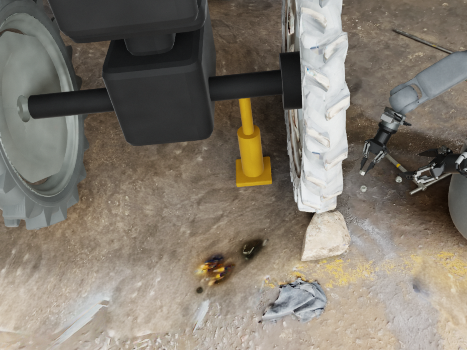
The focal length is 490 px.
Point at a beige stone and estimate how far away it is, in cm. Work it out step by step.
Position in the image: (320, 231)
Edges: (303, 238), (347, 230)
Size in the image = √((347 − 303)² + (238 − 230)²) = 45 px
True size ≈ 15.0 cm
Distance = focal length × true size / size in the image = 490 × 15.0 / 45 = 163.3 cm
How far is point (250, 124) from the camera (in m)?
1.740
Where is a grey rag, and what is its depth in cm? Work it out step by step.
Position in the image: (313, 297)
Edges: (272, 300), (326, 298)
Size in the image = √((326 − 272)² + (300 − 298)²) = 54 px
True size ≈ 16.7 cm
Distance = focal length × true size / size in the image = 490 × 16.7 / 54 = 151.5 cm
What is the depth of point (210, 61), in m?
1.716
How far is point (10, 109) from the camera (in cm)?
160.8
